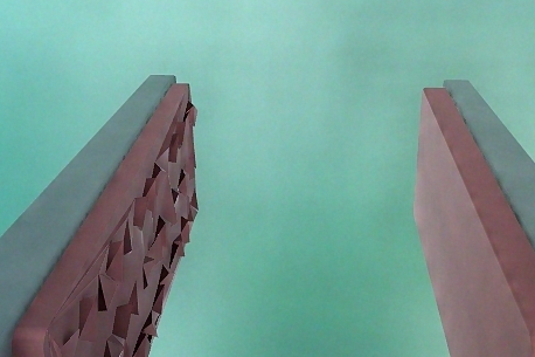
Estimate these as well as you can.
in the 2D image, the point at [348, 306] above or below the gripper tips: below
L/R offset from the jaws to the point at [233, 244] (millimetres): 17 left
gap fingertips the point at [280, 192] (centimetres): 4.7
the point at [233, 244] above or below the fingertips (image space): below
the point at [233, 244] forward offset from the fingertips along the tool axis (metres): 0.039
